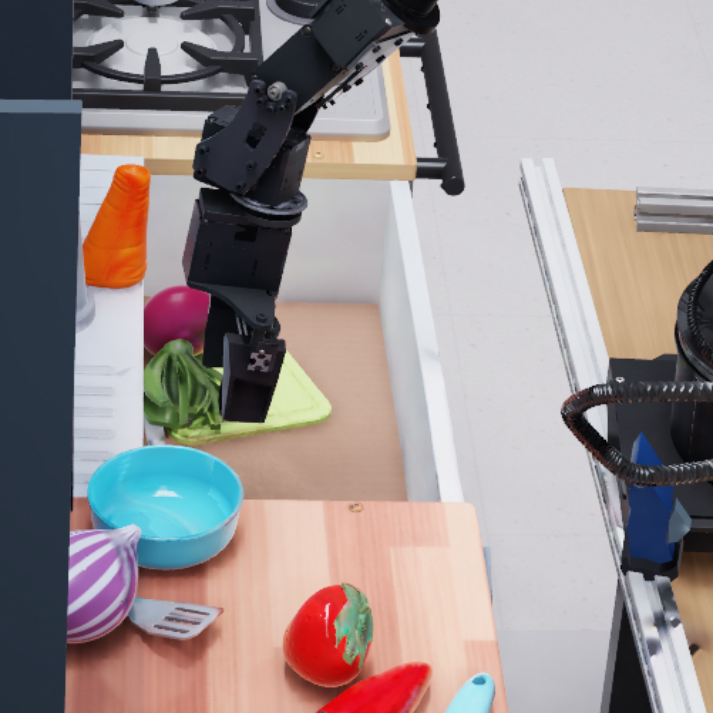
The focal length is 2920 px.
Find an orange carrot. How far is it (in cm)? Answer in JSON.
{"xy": [127, 258], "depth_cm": 156.4}
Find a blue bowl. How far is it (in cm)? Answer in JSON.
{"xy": [177, 500], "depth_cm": 142.0}
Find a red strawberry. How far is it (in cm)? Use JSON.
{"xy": [326, 643], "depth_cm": 129.5}
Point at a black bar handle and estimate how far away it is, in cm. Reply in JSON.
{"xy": [437, 94], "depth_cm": 189.8}
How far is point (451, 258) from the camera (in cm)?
261.3
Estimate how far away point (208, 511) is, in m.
1.414
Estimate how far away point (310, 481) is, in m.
1.611
